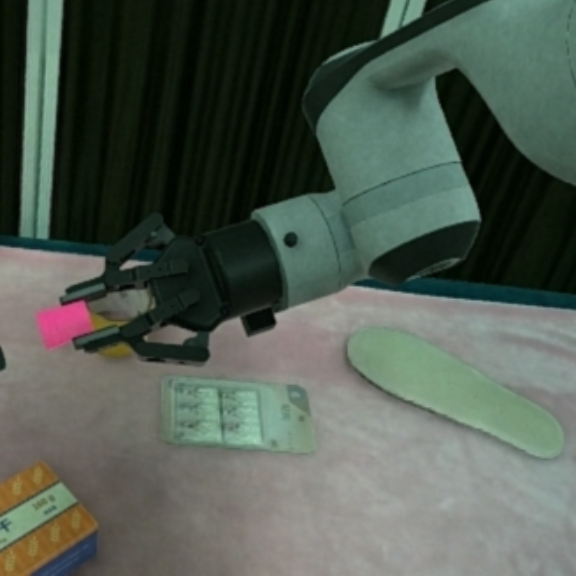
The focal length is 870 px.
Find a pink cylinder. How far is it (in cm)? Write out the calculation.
Position in the image: (64, 325)
Edges: (40, 332), (89, 316)
Size in pixels = sqrt((89 - 40)^2 + (332 - 316)^2) = 52 px
Real size ≈ 4.0 cm
Depth = focal length * real size / size in pixels = 870 * 4.0 / 52 = 66.9 cm
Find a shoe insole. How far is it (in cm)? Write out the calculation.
Position in the image: (403, 373)
Edges: (349, 338), (563, 445)
Size in pixels = sqrt((563 - 349)^2 + (445 - 338)^2) = 239 px
Real size ≈ 27.8 cm
Depth = focal length * real size / size in pixels = 870 * 27.8 / 239 = 101.2 cm
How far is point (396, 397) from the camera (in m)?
1.046
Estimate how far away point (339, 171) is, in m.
0.654
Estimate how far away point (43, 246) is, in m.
1.167
